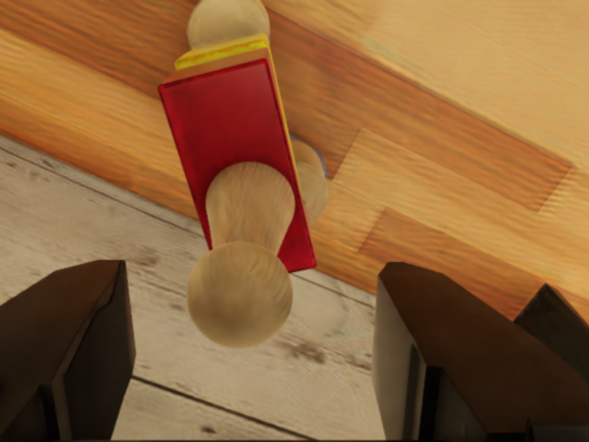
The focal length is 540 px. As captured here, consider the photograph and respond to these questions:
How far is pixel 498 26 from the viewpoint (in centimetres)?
24.3

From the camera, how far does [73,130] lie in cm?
25.2

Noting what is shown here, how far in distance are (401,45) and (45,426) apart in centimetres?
22.3

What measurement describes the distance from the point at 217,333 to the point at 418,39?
0.630ft

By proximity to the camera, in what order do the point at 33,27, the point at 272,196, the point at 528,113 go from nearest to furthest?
the point at 272,196 < the point at 33,27 < the point at 528,113

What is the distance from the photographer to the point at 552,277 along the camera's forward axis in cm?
30.0

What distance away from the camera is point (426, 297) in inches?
3.27

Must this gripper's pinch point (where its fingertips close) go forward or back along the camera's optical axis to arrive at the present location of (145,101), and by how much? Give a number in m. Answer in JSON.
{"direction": "forward", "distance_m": 0.148}

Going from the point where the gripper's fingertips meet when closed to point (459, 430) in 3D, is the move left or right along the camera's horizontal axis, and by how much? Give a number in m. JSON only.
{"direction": "right", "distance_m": 0.025}

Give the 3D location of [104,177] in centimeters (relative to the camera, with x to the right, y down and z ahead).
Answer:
(-9.4, -2.1, 26.2)

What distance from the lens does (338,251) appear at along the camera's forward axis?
0.287 m

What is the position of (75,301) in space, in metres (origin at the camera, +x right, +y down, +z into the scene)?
(-0.032, 0.012, 0.078)

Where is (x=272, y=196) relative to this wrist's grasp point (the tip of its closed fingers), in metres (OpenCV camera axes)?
(0.002, -0.022, 0.032)

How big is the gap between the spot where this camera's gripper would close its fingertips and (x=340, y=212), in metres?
0.181

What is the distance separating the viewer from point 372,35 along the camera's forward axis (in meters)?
0.241

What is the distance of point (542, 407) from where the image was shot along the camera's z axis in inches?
2.22

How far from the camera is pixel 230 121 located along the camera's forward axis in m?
0.139

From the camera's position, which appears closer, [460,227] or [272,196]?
[272,196]

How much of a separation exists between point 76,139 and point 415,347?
0.227 metres

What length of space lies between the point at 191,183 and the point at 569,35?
0.195 metres

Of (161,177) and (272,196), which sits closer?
(272,196)

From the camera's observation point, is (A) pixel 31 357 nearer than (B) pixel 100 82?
Yes

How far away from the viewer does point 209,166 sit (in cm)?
14.4

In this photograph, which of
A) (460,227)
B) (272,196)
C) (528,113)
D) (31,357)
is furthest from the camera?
(460,227)

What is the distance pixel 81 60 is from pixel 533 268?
0.827 ft

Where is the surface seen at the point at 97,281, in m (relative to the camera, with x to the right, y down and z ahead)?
(-0.032, 0.010, 0.085)

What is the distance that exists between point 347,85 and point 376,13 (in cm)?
3.3
